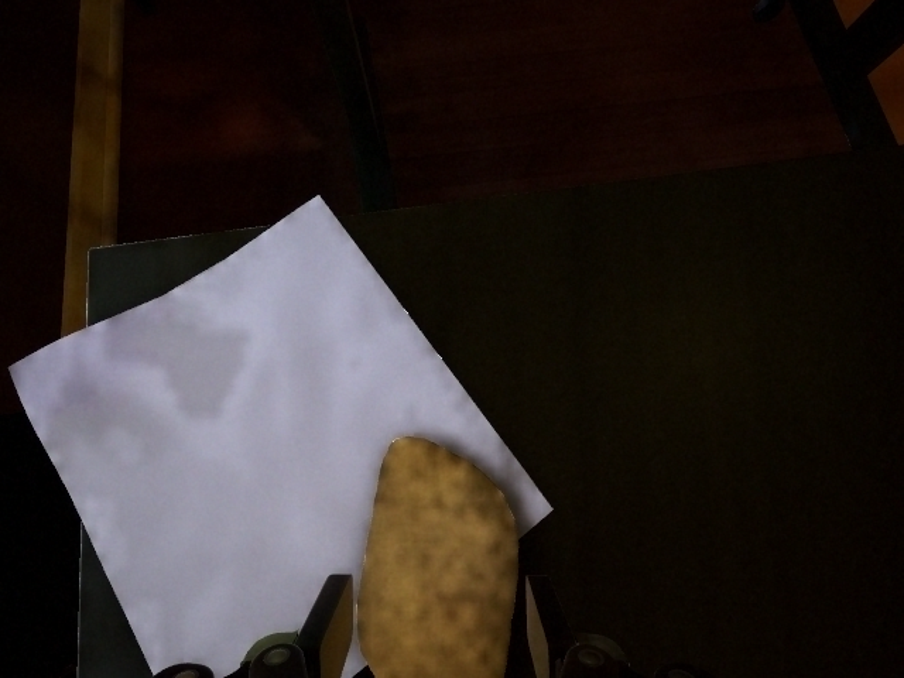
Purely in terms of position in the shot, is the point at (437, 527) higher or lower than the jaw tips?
Higher
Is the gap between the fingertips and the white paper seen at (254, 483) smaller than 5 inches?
Yes
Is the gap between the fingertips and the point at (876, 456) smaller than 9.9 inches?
Yes
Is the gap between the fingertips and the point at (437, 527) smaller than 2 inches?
Yes
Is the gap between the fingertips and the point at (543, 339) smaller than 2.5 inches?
No
